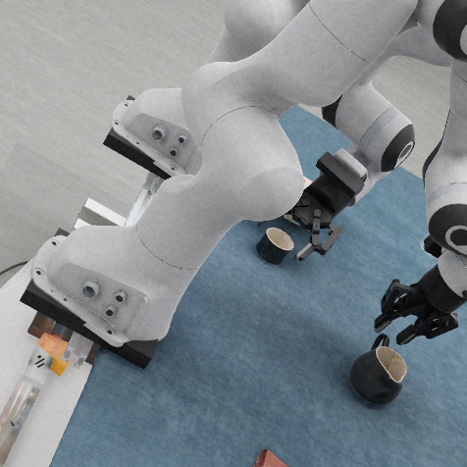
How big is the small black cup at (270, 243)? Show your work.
Actual span: about 5.6 cm
Edges: (261, 236), (287, 255)
Span in pixels = sqrt((287 - 261)^2 + (255 - 236)^2) = 32 px
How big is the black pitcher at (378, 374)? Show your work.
Actual span: about 9.8 cm
Edges: (359, 395), (399, 354)
Span in pixels = sqrt((399 - 359)^2 + (395 - 354)^2) = 57 px
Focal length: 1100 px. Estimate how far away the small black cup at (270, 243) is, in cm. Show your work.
Distance = focal length * actual span / span in pixels = 1100 * 5.6 / 32 = 192.5 cm
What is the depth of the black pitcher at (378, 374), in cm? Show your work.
Distance = focal length * actual span / span in pixels = 1100 * 9.8 / 57 = 189.1 cm
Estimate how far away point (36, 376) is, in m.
2.227
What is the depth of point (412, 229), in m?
2.344
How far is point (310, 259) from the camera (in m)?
2.038
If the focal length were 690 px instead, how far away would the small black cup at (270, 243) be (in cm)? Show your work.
Distance = focal length * actual span / span in pixels = 690 * 5.6 / 32 = 120.7 cm
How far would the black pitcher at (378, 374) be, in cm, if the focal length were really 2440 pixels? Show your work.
Distance = focal length * actual span / span in pixels = 2440 * 9.8 / 57 = 419.5 cm
